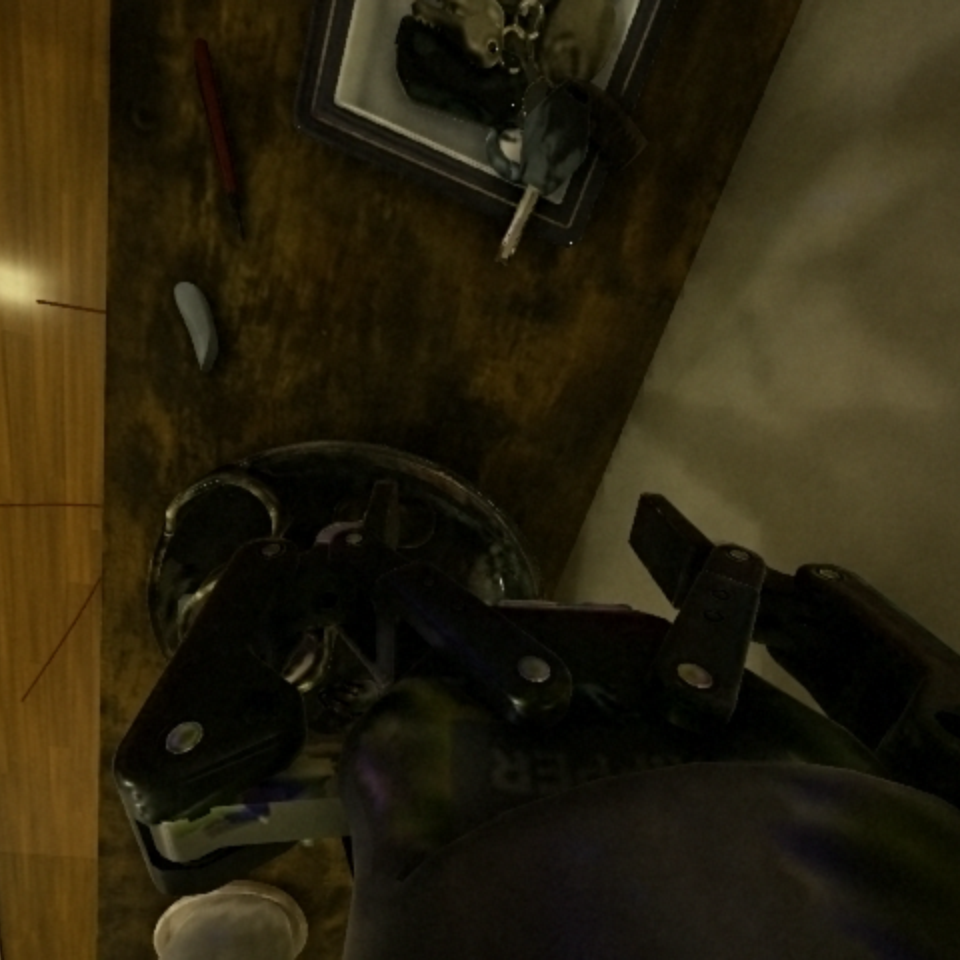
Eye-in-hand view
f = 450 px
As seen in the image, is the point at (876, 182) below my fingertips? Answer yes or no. no
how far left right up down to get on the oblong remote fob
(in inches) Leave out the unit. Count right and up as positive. [-1.0, 6.8]
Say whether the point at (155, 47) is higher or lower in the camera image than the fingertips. higher
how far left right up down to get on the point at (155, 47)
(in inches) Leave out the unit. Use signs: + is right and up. [-6.8, 7.4]
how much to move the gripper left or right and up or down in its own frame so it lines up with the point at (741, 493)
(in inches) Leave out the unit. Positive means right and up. [4.7, -0.7]
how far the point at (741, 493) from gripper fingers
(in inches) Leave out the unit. 5.0
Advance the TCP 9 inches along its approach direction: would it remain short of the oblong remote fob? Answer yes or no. no
